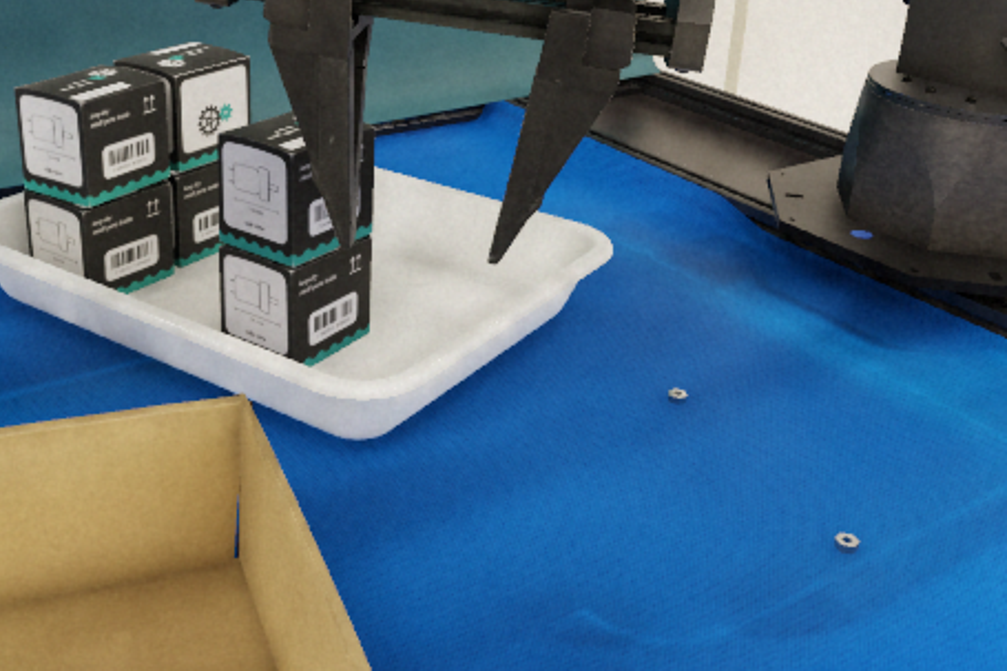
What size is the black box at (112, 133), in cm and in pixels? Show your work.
Physical span ≈ 7.4 cm
Edge pixels: (19, 144), (168, 128)
Span in pixels = √((168 - 19)² + (144 - 128)²) = 150 px
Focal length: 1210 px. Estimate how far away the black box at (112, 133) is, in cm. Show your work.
Depth = focal length · physical span / span in pixels = 1210 · 7.4 / 150 = 59.7 cm
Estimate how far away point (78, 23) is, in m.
0.78
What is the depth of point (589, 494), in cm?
49.3
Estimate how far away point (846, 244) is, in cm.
63.8
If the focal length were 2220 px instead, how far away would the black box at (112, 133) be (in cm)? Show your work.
Depth = focal length · physical span / span in pixels = 2220 · 7.4 / 150 = 109.5 cm
